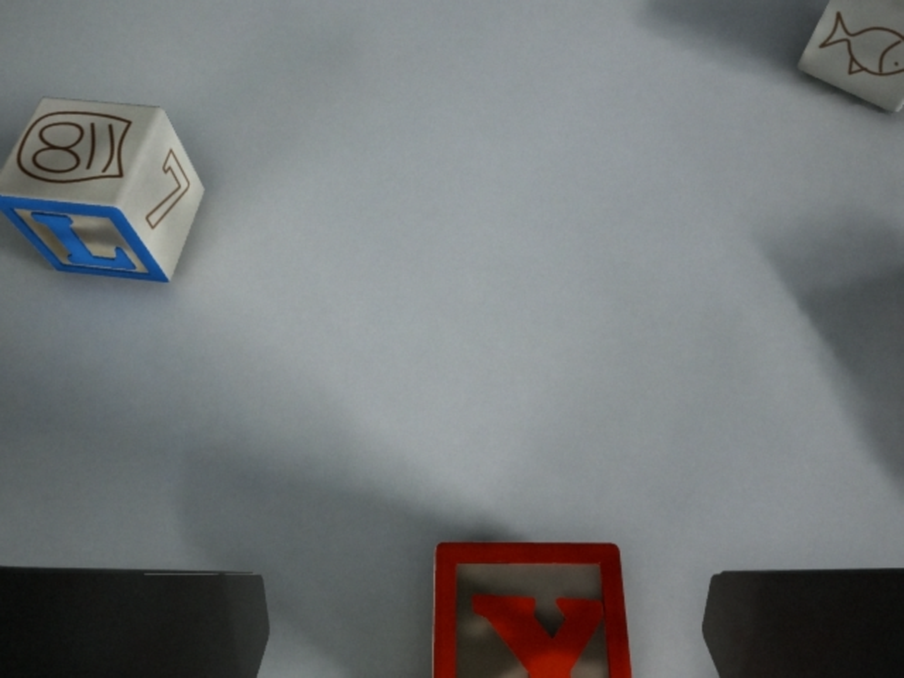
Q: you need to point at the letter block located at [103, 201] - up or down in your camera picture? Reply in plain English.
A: Direction: up.
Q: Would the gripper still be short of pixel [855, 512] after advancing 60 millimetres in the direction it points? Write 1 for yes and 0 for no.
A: 0
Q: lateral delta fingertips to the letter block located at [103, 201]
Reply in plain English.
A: From here, 78 millimetres to the left.
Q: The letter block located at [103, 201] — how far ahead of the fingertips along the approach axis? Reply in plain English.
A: It's 67 millimetres.
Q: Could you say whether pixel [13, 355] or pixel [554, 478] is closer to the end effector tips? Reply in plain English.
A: Pixel [554, 478] sits closer.
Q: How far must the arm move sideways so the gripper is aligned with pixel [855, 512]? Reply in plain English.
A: Just about 78 millimetres to the right.
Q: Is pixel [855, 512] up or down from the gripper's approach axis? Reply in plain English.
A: You'd move down.
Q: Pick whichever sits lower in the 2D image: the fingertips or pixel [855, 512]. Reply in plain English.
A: The fingertips are lower in the 2D image.
